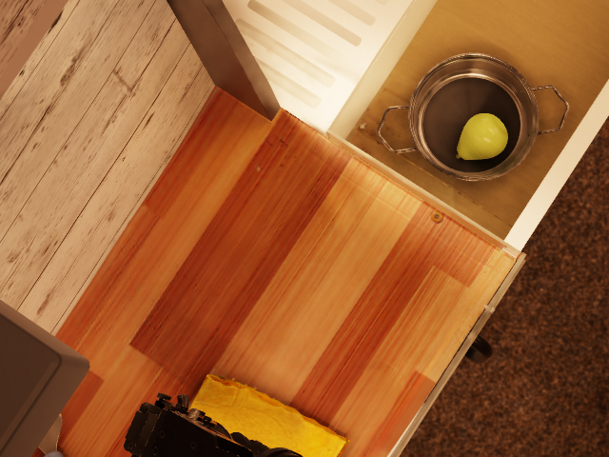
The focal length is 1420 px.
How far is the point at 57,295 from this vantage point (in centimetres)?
95.7

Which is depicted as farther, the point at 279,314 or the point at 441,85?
the point at 441,85

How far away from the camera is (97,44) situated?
29.67 inches

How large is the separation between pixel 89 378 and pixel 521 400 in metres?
0.630

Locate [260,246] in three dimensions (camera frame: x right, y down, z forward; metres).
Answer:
(-0.031, 0.012, 1.010)

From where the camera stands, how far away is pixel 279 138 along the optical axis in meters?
1.019

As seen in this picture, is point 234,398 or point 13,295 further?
point 234,398

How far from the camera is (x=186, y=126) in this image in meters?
1.014

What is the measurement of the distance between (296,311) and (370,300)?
2.08 inches

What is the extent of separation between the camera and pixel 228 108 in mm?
1025

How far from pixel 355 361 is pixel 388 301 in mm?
48

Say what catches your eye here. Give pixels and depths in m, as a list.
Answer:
- pear [489, 131]: 1.075 m
- silver pot [432, 121]: 1.114 m

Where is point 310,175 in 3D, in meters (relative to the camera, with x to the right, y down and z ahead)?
(0.004, -0.038, 1.014)

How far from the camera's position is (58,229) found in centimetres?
87.6

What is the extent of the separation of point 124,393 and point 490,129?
336mm

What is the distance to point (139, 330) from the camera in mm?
1008

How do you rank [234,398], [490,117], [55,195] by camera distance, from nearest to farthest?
[55,195]
[234,398]
[490,117]

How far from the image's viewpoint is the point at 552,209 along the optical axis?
60.12 inches
